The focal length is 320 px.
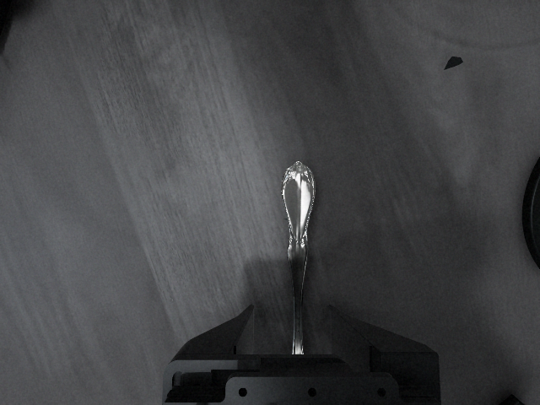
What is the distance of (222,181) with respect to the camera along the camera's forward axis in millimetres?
181

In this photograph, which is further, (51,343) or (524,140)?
(51,343)

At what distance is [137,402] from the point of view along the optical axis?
0.667 ft

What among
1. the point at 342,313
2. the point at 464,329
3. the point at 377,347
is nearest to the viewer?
the point at 377,347

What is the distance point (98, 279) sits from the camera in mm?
192

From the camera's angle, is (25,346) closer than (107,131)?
No

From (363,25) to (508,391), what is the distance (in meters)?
0.234

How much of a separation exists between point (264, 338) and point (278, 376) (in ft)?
0.354

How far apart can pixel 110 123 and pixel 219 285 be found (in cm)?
11.2

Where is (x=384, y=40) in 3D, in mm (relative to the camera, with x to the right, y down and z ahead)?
(60, -86, 168)

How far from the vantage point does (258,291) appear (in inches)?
7.49

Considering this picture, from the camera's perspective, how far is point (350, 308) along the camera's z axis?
0.624ft

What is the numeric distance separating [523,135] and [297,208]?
0.129m

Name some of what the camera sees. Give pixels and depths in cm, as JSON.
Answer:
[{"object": "silver fork", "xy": [299, 186], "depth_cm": 17.7}]

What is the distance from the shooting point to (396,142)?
0.175m

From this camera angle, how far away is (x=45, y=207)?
0.186 metres

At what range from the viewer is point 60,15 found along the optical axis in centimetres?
17.0

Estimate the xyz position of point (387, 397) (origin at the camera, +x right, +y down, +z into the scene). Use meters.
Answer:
(0.034, 0.056, 0.091)
